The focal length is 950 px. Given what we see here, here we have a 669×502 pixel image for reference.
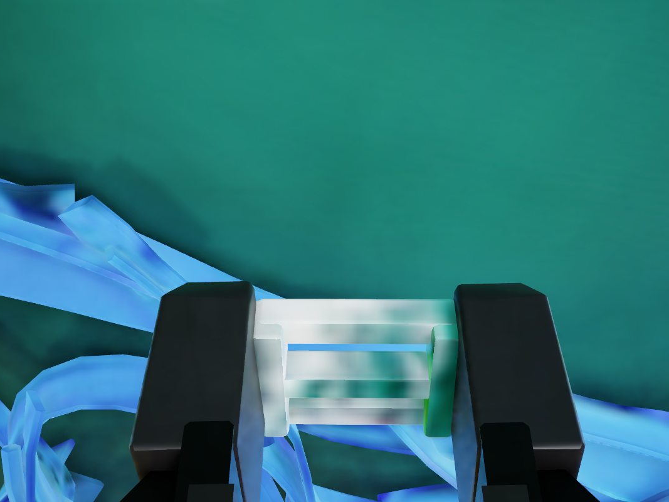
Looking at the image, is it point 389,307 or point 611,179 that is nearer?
point 389,307

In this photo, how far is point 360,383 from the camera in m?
0.092

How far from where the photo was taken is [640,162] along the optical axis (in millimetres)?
161

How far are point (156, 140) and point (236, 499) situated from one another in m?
0.091

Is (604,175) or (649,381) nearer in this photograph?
(604,175)

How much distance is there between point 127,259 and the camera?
6.17 inches

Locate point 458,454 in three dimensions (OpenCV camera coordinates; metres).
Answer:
(0.012, 0.019, 0.090)

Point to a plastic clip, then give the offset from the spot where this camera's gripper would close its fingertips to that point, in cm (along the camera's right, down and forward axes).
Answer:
[408,373], offset (0.5, 0.4, -0.3)

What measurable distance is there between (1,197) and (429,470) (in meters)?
0.122

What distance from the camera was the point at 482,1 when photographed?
5.44 inches

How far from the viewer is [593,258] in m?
0.177

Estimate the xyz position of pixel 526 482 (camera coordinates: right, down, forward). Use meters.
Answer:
(0.015, 0.018, 0.073)

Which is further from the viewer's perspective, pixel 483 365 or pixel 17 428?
pixel 17 428

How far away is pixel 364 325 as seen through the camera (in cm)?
8.9

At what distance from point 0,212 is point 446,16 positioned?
7.5cm

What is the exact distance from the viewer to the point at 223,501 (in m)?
0.070

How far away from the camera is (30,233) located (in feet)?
0.497

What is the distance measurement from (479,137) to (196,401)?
0.091m
